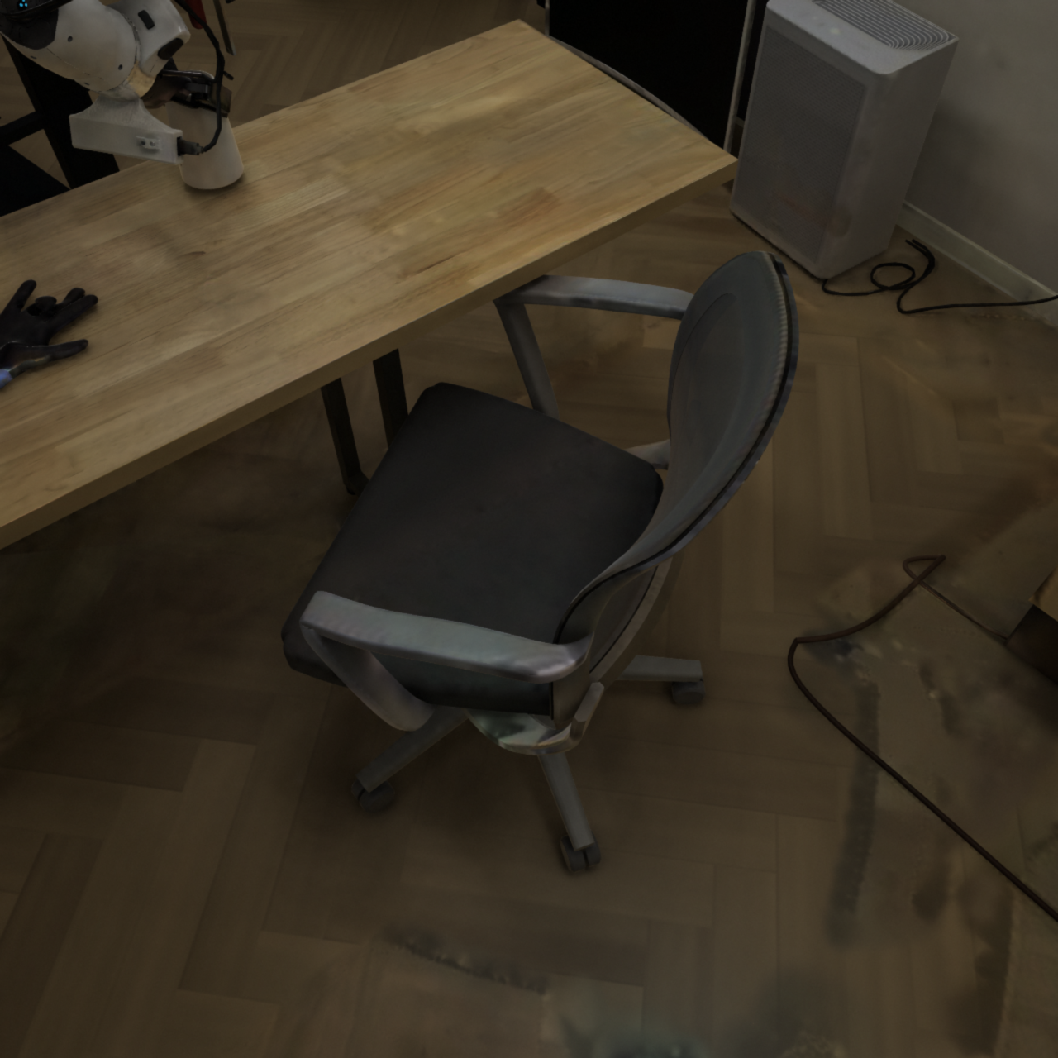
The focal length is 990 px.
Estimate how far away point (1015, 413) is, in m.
2.029
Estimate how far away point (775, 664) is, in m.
1.685
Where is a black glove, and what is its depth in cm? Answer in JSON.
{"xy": [28, 348], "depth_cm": 113.8}
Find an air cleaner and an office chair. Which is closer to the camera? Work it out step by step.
Air cleaner: pixel (861, 155), depth ≈ 201.0 cm
Office chair: pixel (502, 545), depth ≈ 128.1 cm
Compare the depths: 128.1 < 201.0
Closer to the camera: office chair
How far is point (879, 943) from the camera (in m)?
1.416
